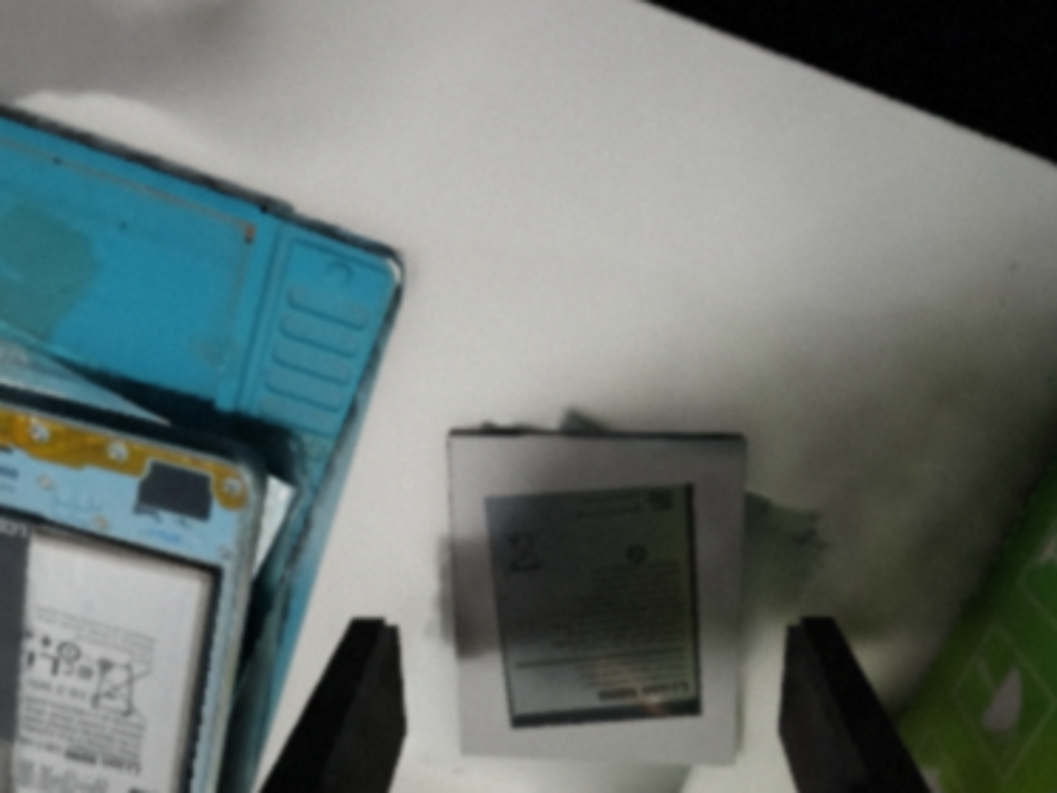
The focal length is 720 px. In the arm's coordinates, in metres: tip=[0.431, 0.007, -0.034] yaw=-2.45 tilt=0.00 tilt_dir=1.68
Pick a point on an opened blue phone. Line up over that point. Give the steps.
Opened blue phone: at (86, 643)
Spot straight below the gripper: (591, 615)
Gap right in the image: about -0.109 m
Gap up in the image: about 0.001 m
Image right, in the arm's axes = (cos(yaw), sin(yaw)) = (cos(-2.45), sin(-2.45)) = (-0.770, -0.638)
Image up, in the arm's axes = (-sin(yaw), cos(yaw)) = (0.638, -0.770)
Move = gap right * image right + gap up * image up = -0.109 * (-0.770, -0.638) + 0.001 * (0.638, -0.770) = (0.085, 0.069) m
Target = tip + move = (0.431, 0.007) + (0.085, 0.069) = (0.516, 0.076) m
Length of the move = sqrt(0.085^2 + 0.069^2) = 0.109 m
Lined up to begin with (within 0.02 m)? 0.109 >= 0.02, so no
